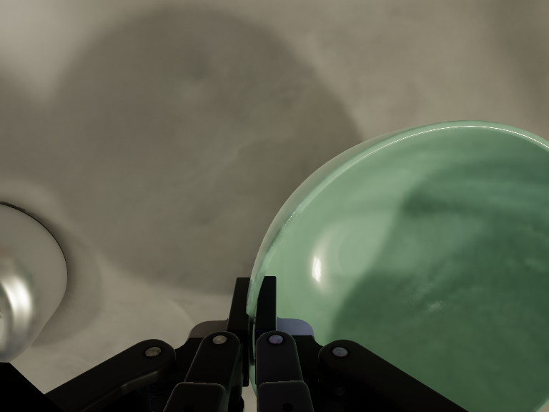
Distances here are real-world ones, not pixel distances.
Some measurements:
the spot at column 346, row 236 to the spot at column 245, row 351 straight line	102mm.
the spot at column 144, row 179 to the spot at column 60, row 107 straight line	55mm.
the spot at column 199, row 211 to the spot at column 38, row 23 straight line	122mm.
lens-to-spot at column 346, row 236 distance	204mm.
depth to the spot at column 199, row 211	219mm.
the spot at column 60, row 107 z-depth	192mm.
depth to the spot at column 38, row 23	180mm.
